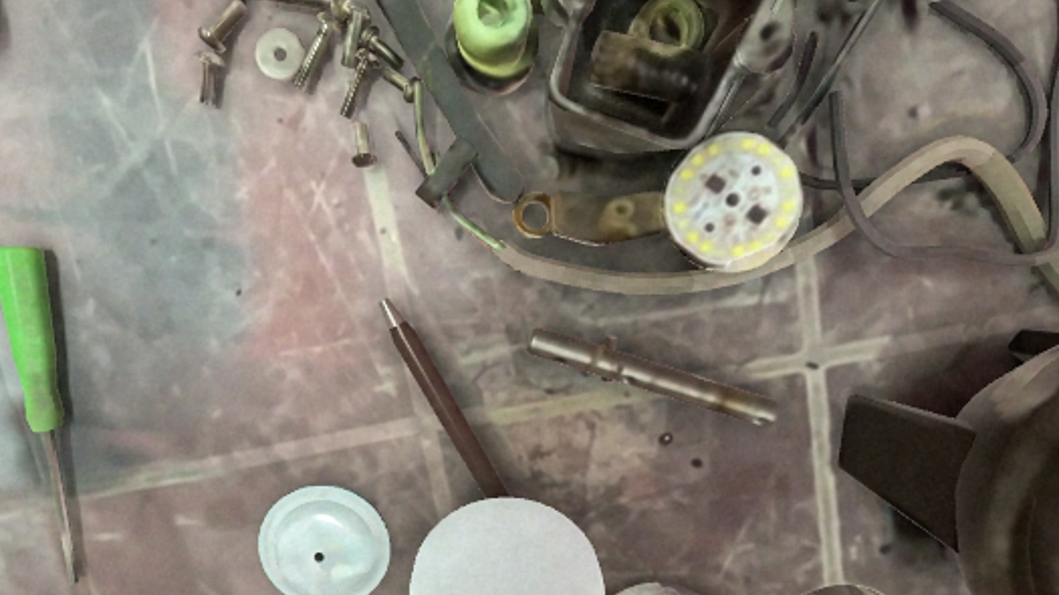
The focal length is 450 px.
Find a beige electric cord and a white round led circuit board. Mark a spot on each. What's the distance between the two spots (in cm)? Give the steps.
Beige electric cord: at (642, 285), depth ≈ 15.4 cm
White round led circuit board: at (707, 194), depth ≈ 14.0 cm
Gap in the image plane ≈ 3.2 cm
Depth gap = 15.4 - 14.0 = 1.4 cm
Distance = √(gap in the image plane² + depth gap²) = √(3.2² + 1.4²) = 3.5 cm
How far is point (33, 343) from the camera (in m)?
0.155
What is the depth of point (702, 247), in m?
0.142
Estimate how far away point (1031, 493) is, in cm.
11.1
